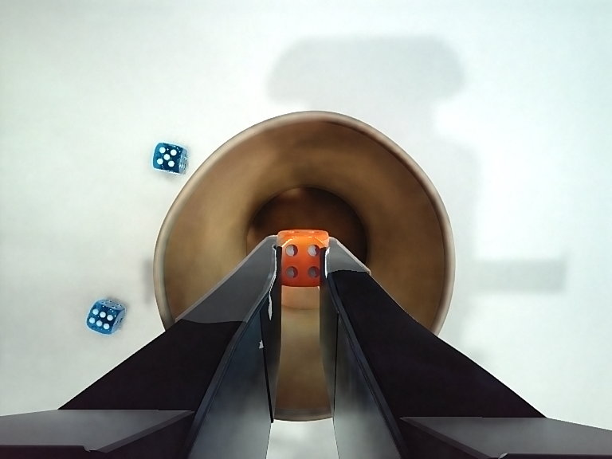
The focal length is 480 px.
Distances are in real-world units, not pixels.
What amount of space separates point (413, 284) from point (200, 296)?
64mm

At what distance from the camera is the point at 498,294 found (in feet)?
0.695

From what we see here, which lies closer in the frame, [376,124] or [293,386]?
[293,386]

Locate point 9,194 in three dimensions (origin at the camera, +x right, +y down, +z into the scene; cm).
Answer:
(-13.3, -1.6, 21.3)

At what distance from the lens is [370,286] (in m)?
0.083

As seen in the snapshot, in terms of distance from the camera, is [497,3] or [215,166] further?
[497,3]

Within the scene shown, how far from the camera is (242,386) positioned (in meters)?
0.068

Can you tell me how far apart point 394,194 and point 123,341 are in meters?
0.143

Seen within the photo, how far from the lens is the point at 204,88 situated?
21.2 centimetres

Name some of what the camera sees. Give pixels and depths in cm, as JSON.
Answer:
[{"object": "blue die", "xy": [110, 314], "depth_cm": 20.1}]

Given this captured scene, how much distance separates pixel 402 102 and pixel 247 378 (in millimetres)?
169

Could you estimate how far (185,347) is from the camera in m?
0.064

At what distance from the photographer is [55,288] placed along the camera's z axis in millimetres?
213

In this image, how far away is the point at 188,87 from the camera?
212 millimetres

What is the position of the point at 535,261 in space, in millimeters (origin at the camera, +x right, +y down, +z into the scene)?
(102, 14, 212)

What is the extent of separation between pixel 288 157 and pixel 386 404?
0.107m

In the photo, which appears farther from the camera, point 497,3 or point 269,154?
point 497,3

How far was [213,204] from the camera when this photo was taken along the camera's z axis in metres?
0.142
